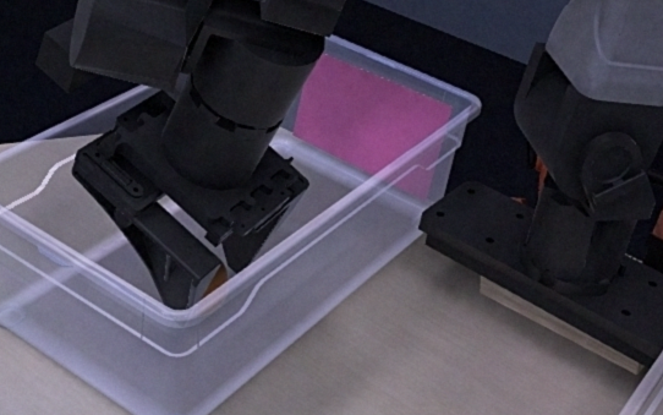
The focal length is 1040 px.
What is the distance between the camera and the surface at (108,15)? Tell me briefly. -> Maybe 489 millimetres.
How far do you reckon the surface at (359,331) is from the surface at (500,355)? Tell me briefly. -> About 94 millimetres apart.
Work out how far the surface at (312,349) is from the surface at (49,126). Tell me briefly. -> Roughly 1642 millimetres in a straight line.
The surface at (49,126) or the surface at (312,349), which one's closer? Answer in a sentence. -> Pretty sure it's the surface at (312,349).
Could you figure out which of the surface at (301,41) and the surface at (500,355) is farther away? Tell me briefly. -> The surface at (500,355).
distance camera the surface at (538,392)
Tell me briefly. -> Close to 653 millimetres.
